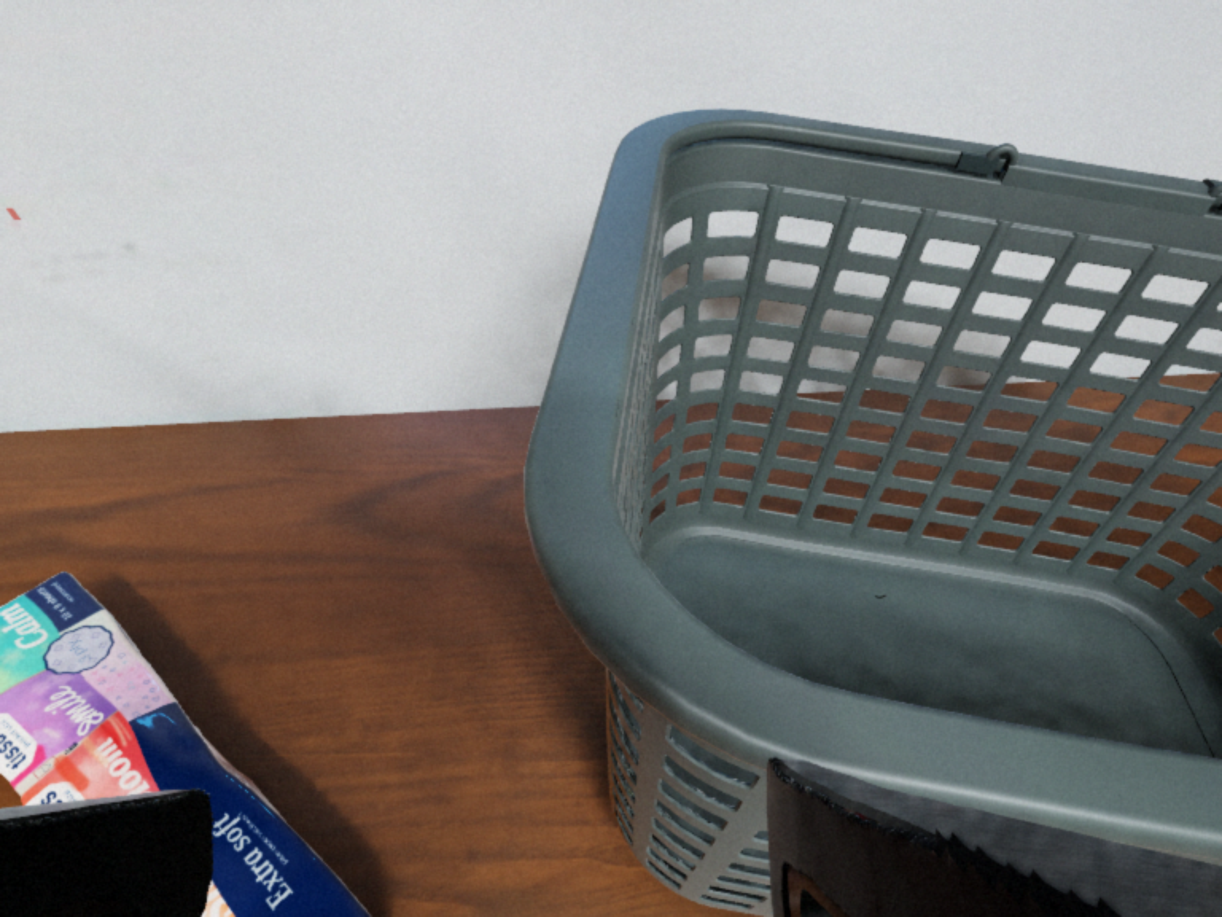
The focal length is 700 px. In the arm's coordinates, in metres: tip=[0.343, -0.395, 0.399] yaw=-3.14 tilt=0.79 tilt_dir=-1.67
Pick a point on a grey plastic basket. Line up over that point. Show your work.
Grey plastic basket: pixel (1117, 758)
Where the gripper would land: below the picture
Gap right in the picture ≈ 0.103 m
Gap up in the picture ≈ 0.021 m
Picture right, in the arm's axes = (cos(yaw), sin(yaw)) = (cos(-3.14), sin(-3.14)) = (-1.000, -0.002)
Picture up, in the arm's axes = (-sin(yaw), cos(yaw)) = (0.002, -1.000)
Move = gap right × picture right + gap up × picture up = 0.103 × (-1.000, -0.002) + 0.021 × (0.002, -1.000) = (-0.103, -0.021) m
Goal = tip + move = (0.343, -0.395) + (-0.103, -0.021) = (0.240, -0.416) m
Length of the move = √((-0.103)² + (-0.021)²) = 0.105 m
Already lined up (within 0.02 m)? 0.105 ≥ 0.02, so no
